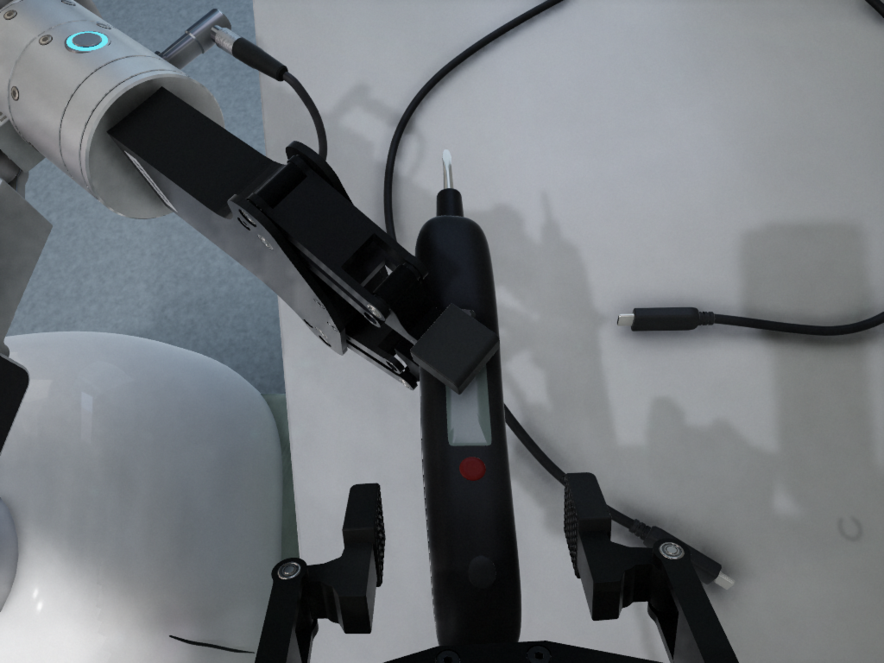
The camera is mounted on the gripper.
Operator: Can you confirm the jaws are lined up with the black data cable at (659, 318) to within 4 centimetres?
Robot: no
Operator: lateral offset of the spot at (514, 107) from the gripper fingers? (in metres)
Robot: 0.035 metres to the right, more or less.
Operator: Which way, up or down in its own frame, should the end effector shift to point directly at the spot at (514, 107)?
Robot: In the gripper frame, the vertical direction toward the spot at (514, 107) is up.
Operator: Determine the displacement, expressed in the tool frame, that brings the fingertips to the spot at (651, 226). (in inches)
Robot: Go 4.0 inches to the right, 0.9 inches up and 7.7 inches forward.
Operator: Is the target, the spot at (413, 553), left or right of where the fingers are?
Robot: My answer: left.
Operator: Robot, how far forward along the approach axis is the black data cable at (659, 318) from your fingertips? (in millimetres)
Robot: Still 146 millimetres.
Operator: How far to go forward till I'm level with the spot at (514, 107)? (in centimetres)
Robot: 25.7 centimetres.
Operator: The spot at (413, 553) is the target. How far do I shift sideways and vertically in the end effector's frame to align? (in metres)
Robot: The in-plane displacement from the gripper axis to the spot at (413, 553) amounts to 0.020 metres to the left and 0.095 metres down.
